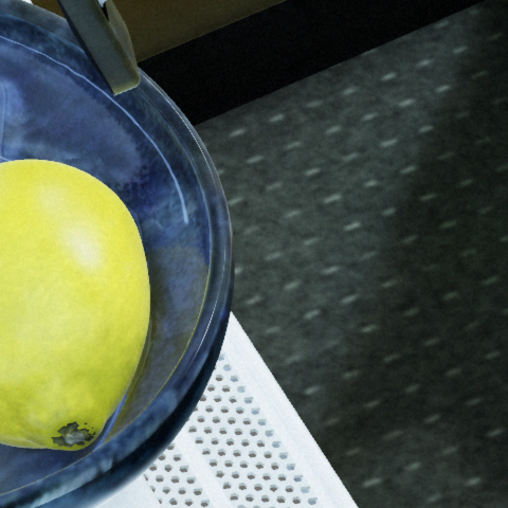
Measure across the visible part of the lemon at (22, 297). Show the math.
Physical size: about 7.1 cm
Edge pixels: (12, 446), (33, 159)
Size in pixels = sqrt((33 - 12)^2 + (446 - 159)^2) = 288 px
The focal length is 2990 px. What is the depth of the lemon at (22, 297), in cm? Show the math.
Depth = focal length * physical size / size in pixels = 2990 * 7.1 / 288 = 73.7 cm
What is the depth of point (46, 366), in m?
0.72
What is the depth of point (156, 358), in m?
0.75
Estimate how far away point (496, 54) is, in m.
1.92
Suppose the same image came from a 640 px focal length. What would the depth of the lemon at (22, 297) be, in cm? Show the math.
Depth = focal length * physical size / size in pixels = 640 * 7.1 / 288 = 15.8 cm
